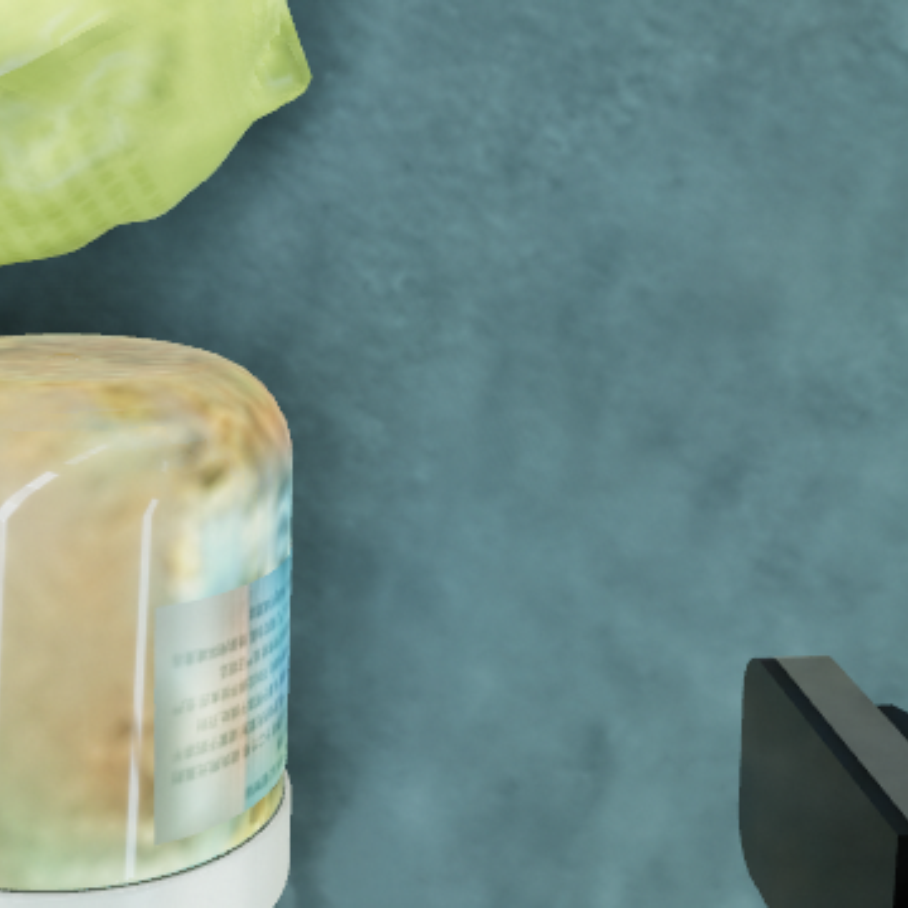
Q: which direction should the robot hand go, and how much, to face point (238,795) straight on
Measure in millimetres. Format: JSON Count right and down as positive.
A: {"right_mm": -7, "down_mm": 33}
Q: Depth to the white-lidded jar near (122,639), please. Measure in millimetres. Format: JSON
A: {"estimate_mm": 197}
Q: The white-lidded jar near (122,639) sits on which side of the fingers, left or right? Format: JSON
A: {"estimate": "left"}
Q: What's the remaining forward stroke to point (238,795) in millimetres? Format: JSON
A: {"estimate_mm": 53}
